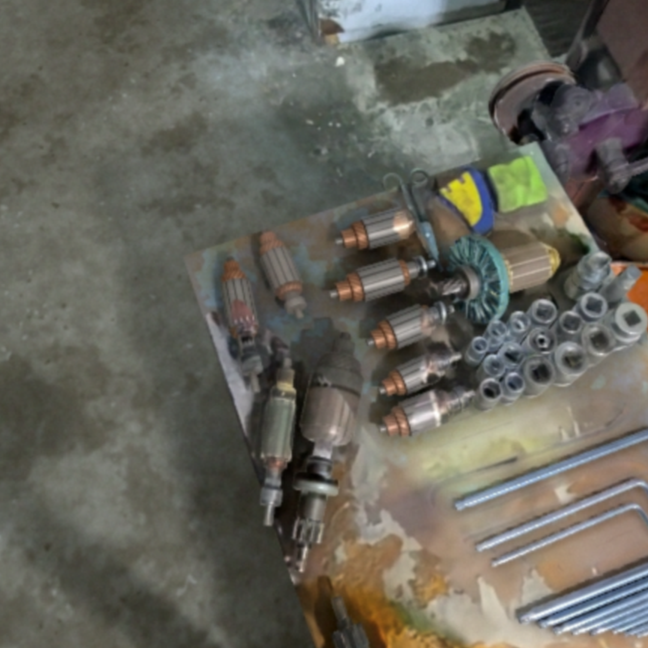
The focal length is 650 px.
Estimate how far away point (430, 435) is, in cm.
58.7
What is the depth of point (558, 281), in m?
0.645
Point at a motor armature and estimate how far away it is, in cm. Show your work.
Pixel: (236, 325)
Edges: (227, 327), (258, 321)
Apparent size = sqrt((258 - 227)**2 + (327 - 321)**2) = 32 px
Physical size ~ 2.9 cm
Distance = focal length * physical size / apparent size = 650 * 2.9 / 32 = 58.9 cm
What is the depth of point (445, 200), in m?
0.655
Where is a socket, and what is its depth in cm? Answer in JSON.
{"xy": [514, 388], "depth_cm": 58.6}
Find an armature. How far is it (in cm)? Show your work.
Pixel: (336, 405)
Edges: (301, 570), (344, 332)
Apparent size = sqrt((344 - 301)**2 + (570 - 332)**2) = 242 px
Physical size ~ 20.2 cm
Distance = focal length * physical size / apparent size = 650 * 20.2 / 242 = 54.3 cm
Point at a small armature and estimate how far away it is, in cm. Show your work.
Pixel: (418, 378)
Edges: (379, 391), (461, 354)
Apparent size = sqrt((461 - 379)**2 + (391 - 354)**2) = 90 px
Physical size ~ 8.3 cm
Distance = focal length * physical size / apparent size = 650 * 8.3 / 90 = 59.9 cm
